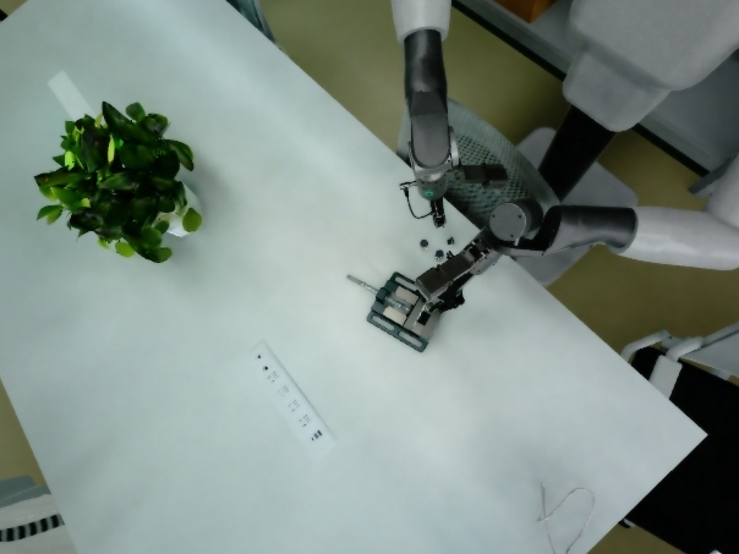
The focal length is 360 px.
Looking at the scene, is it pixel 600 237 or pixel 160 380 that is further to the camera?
pixel 160 380

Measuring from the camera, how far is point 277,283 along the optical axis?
911mm

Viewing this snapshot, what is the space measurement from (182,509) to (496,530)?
0.683m

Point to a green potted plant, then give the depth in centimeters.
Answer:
(82, 154), 75.4 centimeters

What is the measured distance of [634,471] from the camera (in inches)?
26.94

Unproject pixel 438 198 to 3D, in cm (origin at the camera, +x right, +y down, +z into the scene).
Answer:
(13.5, -15.2, 69.5)

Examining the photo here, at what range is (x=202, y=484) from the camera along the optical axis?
0.817 metres

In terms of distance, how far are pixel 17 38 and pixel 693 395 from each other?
2484 millimetres

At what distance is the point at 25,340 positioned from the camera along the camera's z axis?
99.7 centimetres

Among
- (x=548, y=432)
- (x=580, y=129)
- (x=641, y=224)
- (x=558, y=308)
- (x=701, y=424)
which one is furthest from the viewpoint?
(x=701, y=424)

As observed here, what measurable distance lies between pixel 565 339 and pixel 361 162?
2.141 feet

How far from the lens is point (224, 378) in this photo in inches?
34.32

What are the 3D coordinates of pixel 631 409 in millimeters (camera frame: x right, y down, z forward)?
(527, 265, 711)

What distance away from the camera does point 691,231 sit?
1.732 feet

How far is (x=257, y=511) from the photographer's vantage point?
0.783 meters

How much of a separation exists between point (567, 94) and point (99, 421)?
135.3cm

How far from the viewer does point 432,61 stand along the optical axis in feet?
1.754

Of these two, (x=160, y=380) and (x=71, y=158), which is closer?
(x=71, y=158)

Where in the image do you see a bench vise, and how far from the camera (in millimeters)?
(404,324), 786 millimeters

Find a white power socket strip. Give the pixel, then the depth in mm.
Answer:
(307, 429), 806 mm
